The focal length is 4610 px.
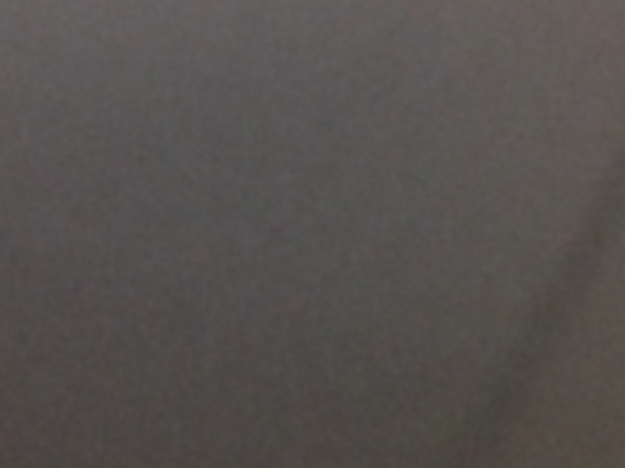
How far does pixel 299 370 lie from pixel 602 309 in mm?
306

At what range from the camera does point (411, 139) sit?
4135mm

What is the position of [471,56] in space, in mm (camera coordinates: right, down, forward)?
(141, -158, 4099)

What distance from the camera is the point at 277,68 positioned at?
13.206 feet

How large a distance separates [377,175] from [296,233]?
0.090 meters

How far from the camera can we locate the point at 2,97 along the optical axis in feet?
12.905

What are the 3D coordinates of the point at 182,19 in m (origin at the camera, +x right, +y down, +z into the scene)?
(-0.111, -0.184, 3.952)

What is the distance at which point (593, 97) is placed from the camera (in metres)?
4.184

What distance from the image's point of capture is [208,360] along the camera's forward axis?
13.817 feet

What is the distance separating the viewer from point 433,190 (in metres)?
4.183

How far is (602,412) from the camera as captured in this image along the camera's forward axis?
444.5 centimetres

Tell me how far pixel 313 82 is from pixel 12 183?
0.280m

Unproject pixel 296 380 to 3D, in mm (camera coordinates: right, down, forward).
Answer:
(-15, 136, 4268)

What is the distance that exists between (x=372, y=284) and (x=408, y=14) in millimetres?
304

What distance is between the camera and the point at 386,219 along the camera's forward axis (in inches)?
164.71

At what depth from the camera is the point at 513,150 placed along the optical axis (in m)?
4.188
